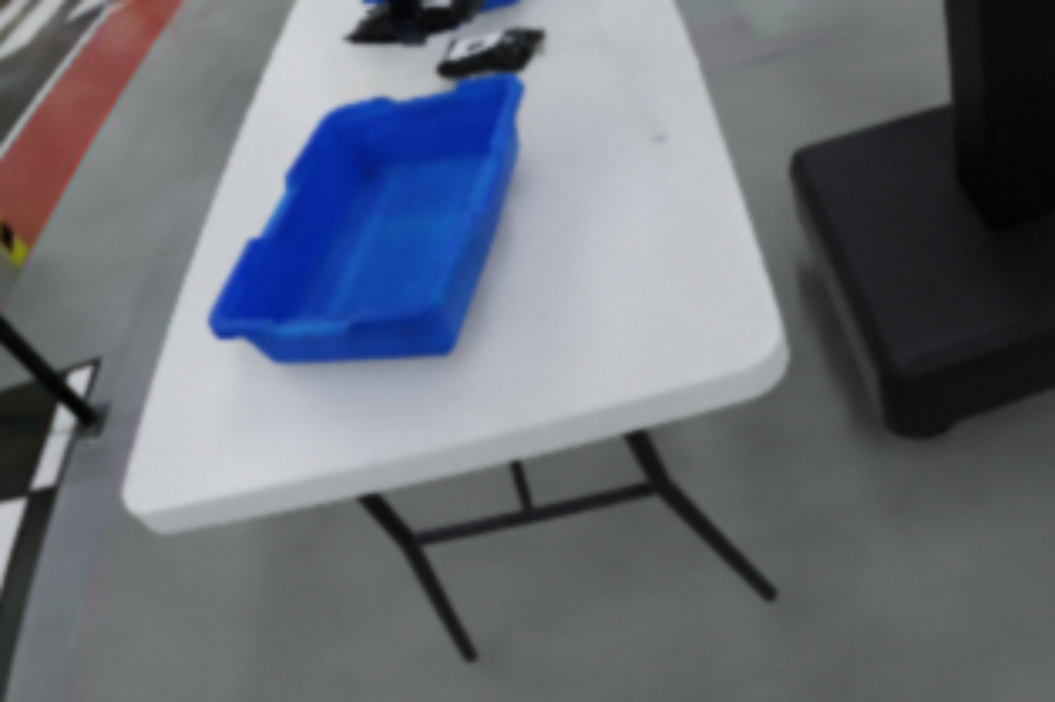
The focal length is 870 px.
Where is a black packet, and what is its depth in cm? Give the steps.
Location: (515, 41)
Endpoints: (440, 61), (533, 46)
Span in the image = √((533 − 440)² + (61 − 46)²) = 94 px
Actual span ≈ 11.3 cm
Depth = focal length × actual span / span in the image = 870 × 11.3 / 94 = 104.6 cm
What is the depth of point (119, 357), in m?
2.114
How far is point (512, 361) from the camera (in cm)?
67.0
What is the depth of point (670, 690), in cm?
116.1
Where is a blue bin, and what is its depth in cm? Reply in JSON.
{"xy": [391, 267], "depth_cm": 79.3}
